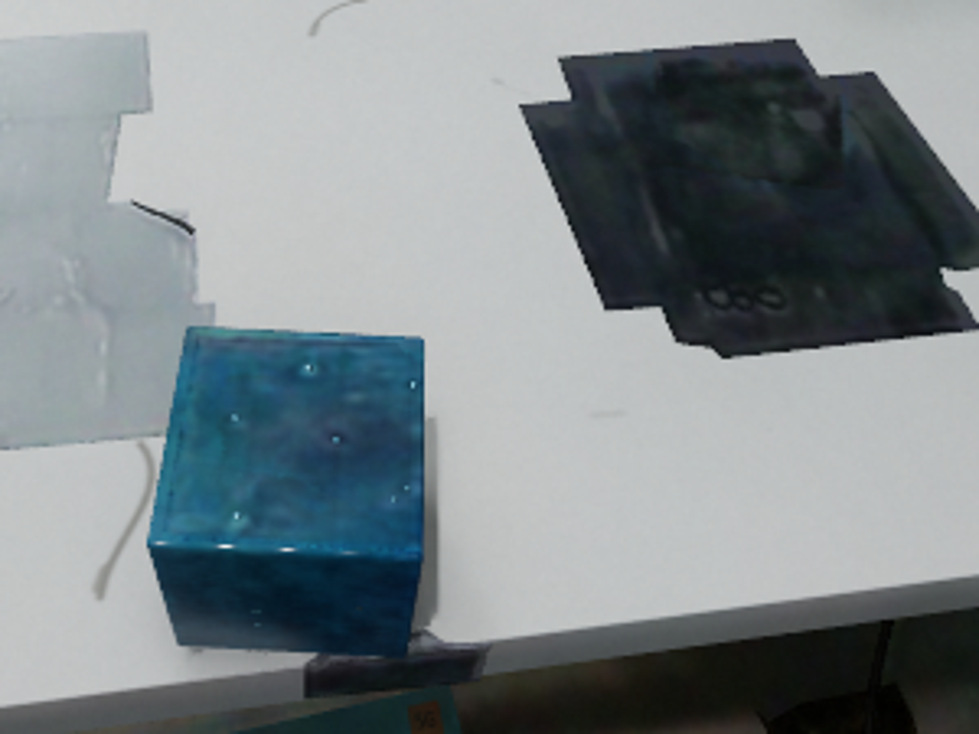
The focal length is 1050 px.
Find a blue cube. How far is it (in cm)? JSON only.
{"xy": [292, 562], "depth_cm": 22.2}
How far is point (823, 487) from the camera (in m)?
0.297
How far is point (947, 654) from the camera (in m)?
1.036
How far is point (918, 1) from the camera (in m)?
0.444
